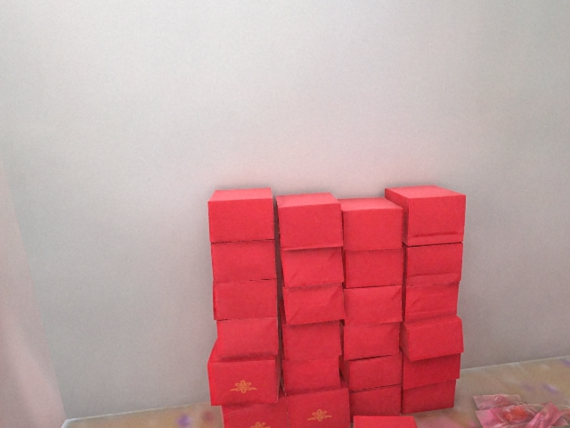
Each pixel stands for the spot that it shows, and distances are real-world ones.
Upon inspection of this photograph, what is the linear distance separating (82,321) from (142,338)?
0.248ft

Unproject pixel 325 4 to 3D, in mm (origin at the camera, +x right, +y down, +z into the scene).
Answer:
(44, -229, 397)

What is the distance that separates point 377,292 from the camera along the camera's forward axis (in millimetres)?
412

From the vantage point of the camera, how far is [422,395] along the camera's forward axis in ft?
1.50

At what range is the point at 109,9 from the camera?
375 mm

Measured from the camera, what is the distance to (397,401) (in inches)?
17.92

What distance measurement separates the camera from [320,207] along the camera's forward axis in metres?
0.38

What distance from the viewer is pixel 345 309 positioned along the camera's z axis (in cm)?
41.5

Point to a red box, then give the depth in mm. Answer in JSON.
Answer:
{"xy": [309, 339], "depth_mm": 418}

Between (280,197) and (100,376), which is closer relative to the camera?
(280,197)

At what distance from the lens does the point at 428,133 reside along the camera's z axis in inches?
17.53

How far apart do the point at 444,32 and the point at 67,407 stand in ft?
2.20

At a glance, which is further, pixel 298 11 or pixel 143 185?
pixel 143 185

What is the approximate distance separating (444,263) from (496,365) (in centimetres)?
25.7

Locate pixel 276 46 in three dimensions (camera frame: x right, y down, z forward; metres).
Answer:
(-0.009, -0.185, 0.402)

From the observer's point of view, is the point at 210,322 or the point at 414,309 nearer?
the point at 414,309

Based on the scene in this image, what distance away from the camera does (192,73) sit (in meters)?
0.40

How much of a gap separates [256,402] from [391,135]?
13.87 inches
